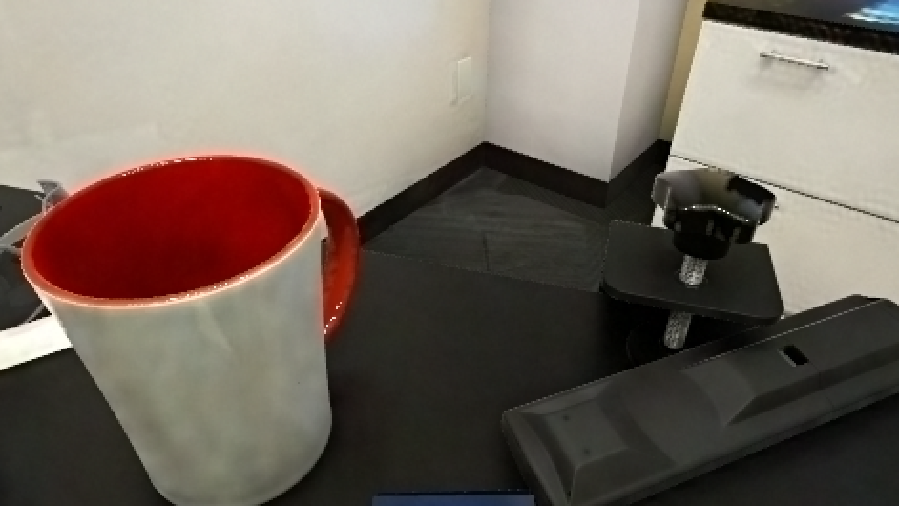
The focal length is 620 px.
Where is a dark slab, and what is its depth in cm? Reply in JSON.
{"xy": [669, 436], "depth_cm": 24.0}
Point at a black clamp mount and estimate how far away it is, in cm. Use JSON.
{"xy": [709, 226], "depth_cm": 24.2}
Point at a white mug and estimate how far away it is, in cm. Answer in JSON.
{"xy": [163, 266], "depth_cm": 24.4}
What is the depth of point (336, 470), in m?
0.25
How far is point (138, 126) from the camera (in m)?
1.15
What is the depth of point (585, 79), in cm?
181.9
